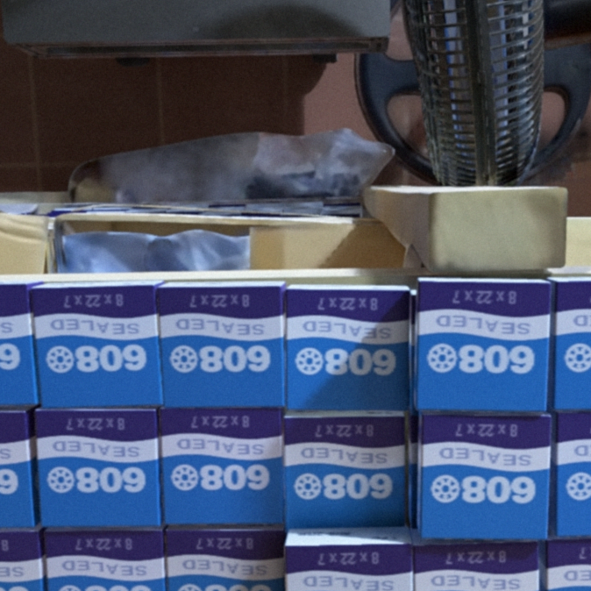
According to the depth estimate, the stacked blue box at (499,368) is 242 millimeters from the camera.
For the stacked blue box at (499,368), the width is 36 millimeters.
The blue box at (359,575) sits 252 millimeters from the camera.
